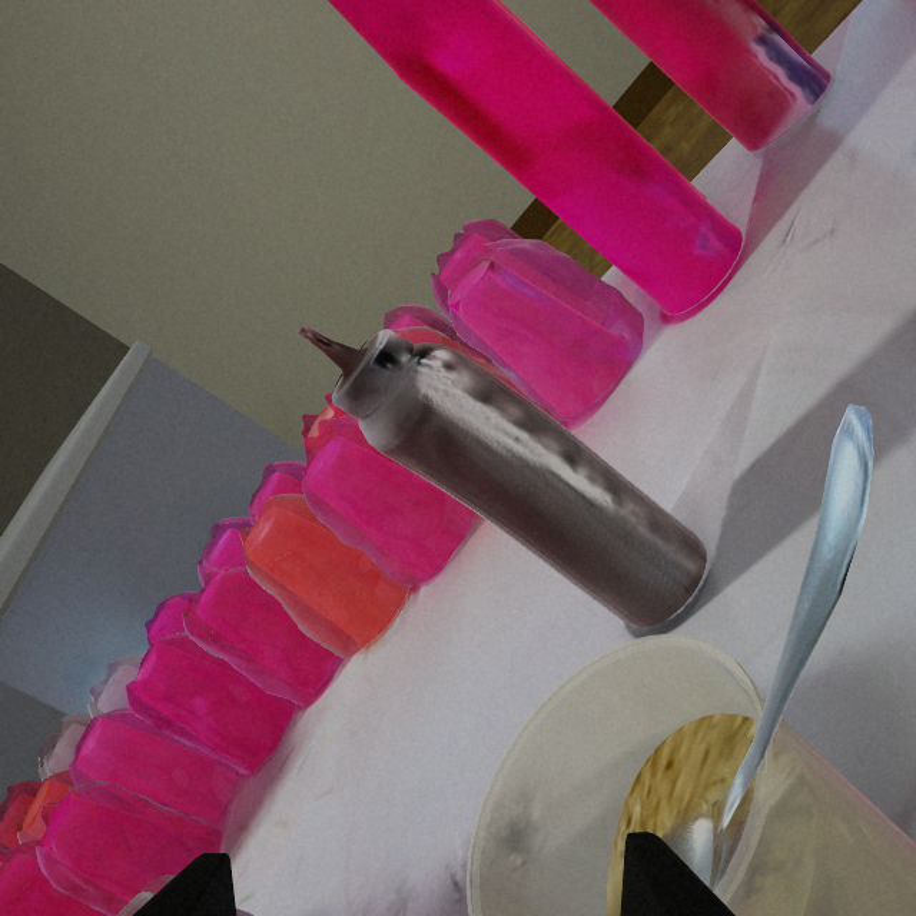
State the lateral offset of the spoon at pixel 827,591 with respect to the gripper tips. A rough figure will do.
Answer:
Right by 7 cm.
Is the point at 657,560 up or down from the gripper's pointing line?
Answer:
Down.
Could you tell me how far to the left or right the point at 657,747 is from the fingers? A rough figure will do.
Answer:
Right by 6 cm.
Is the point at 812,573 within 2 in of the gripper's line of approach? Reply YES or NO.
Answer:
NO.
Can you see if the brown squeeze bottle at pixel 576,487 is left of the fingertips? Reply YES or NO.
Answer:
NO.
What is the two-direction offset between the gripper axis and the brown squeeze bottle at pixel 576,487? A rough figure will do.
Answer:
Right by 6 cm / down by 10 cm.
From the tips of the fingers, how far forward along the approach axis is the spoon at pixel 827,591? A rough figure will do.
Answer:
8 cm.
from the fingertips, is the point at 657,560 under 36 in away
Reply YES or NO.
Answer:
YES.
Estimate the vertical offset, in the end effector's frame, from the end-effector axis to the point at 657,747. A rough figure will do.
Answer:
Down by 11 cm.
